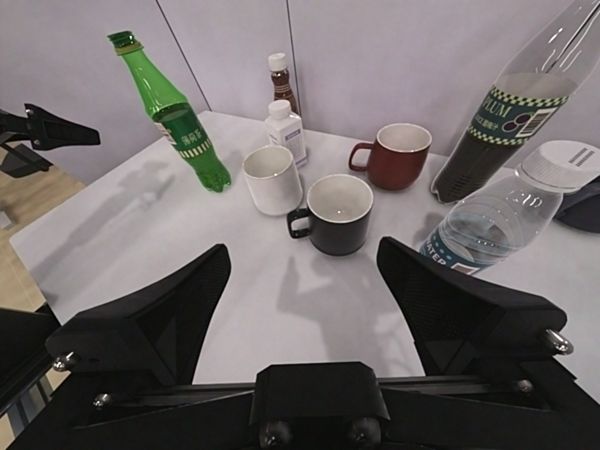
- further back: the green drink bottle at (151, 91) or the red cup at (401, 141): the red cup
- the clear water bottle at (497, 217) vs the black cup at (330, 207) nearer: the clear water bottle
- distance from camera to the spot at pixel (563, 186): 11.1 cm
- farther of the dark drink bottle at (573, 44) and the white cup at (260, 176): the white cup
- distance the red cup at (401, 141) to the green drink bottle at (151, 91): 39.2 cm
